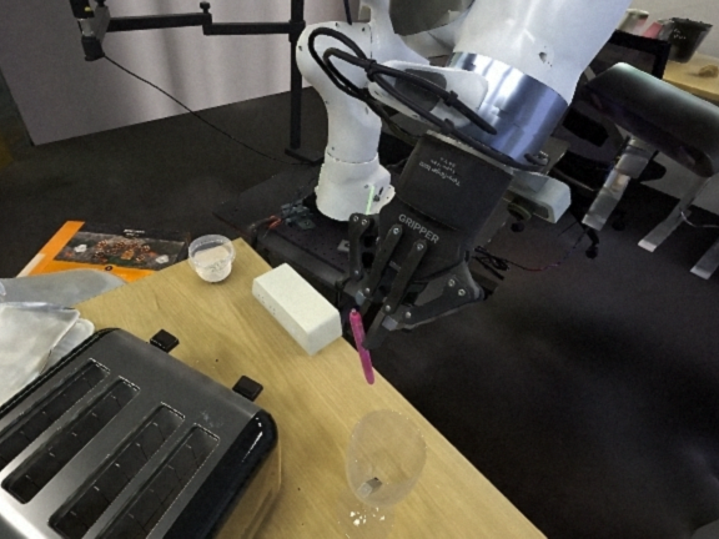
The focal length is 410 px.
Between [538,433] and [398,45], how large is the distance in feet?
4.480

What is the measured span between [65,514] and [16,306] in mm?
379

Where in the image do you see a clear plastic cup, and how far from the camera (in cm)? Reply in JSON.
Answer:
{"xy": [214, 251], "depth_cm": 85.9}

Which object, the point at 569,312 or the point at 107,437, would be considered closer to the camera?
the point at 107,437

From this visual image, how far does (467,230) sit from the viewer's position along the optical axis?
0.302m

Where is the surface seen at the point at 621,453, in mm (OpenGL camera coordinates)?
(898, -636, -1499)

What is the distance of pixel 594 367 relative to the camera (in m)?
1.766

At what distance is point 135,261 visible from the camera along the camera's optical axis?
3.422ft

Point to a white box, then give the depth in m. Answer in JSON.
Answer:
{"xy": [312, 321], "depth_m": 0.724}

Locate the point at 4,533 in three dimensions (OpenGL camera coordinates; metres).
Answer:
(-0.312, -0.232, -0.343)

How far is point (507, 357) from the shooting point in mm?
1746

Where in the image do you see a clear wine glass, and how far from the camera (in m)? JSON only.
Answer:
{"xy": [378, 438], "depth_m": 0.494}

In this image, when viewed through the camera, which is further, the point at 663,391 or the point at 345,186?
the point at 663,391

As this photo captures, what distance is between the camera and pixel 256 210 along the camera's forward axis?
1.066 meters

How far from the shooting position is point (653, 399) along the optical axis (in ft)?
5.526

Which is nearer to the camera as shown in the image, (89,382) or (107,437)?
(107,437)

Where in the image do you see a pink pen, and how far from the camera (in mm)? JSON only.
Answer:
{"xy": [353, 315], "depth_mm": 335}

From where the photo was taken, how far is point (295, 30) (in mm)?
1055

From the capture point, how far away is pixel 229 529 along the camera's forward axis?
1.352 feet

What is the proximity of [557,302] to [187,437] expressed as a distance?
1.944 m

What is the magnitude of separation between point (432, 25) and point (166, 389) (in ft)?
1.450
